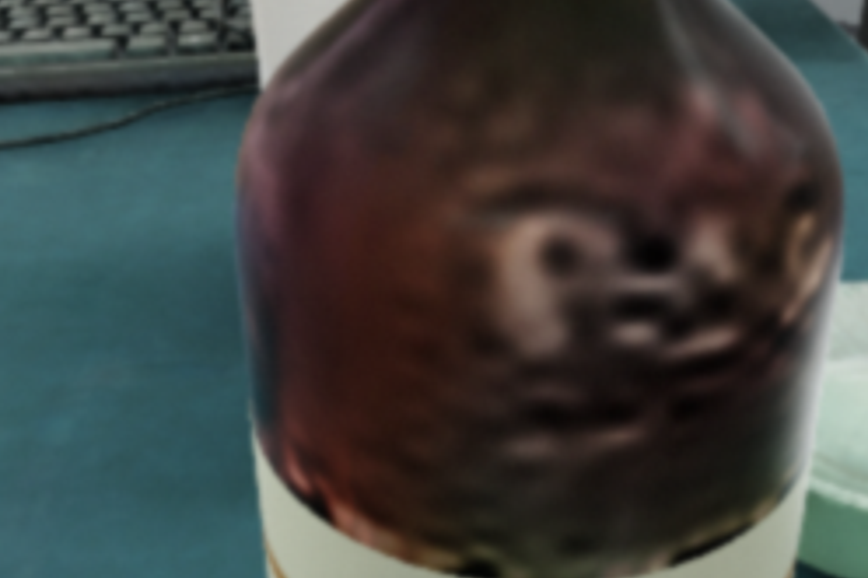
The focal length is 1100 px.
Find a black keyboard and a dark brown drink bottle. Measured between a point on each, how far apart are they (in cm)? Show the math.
Black keyboard: at (124, 43), depth: about 55.4 cm
Dark brown drink bottle: at (568, 232), depth: about 8.8 cm
Offset in the image plane: about 18.7 cm
Depth offset = 55.4 - 8.8 = 46.6 cm
Total distance = sqrt(offset in the image plane^2 + depth offset^2) = sqrt(18.7^2 + 46.6^2) = 50.2 cm
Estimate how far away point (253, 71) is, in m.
0.535
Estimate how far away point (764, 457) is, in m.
0.103
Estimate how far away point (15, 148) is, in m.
0.477
